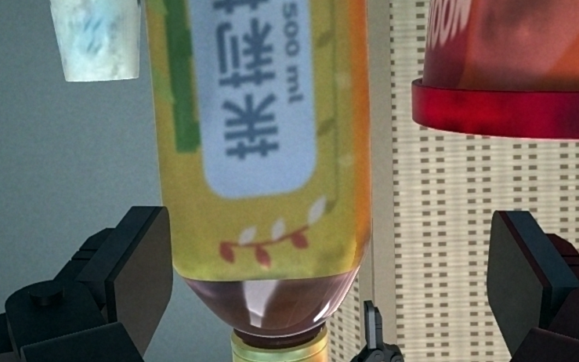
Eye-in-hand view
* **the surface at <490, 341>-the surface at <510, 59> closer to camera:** The surface at <510, 59>
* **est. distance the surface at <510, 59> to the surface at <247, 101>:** 7.4 cm
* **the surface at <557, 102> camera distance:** 18.0 cm
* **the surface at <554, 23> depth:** 18.3 cm
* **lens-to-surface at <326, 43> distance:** 17.9 cm
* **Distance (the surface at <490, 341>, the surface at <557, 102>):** 102.5 cm
